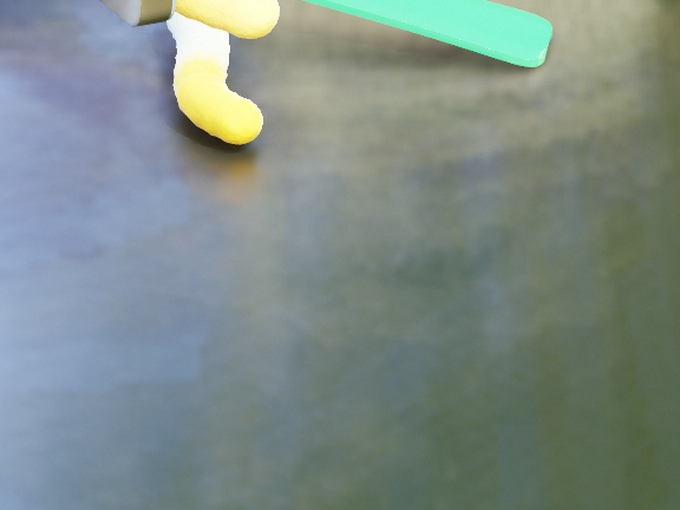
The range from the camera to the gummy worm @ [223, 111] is 493mm.
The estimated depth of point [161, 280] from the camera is 451mm.
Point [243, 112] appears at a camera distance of 492mm.
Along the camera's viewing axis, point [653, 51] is 547mm out.
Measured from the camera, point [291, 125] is 506mm away.
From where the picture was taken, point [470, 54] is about 540mm away.
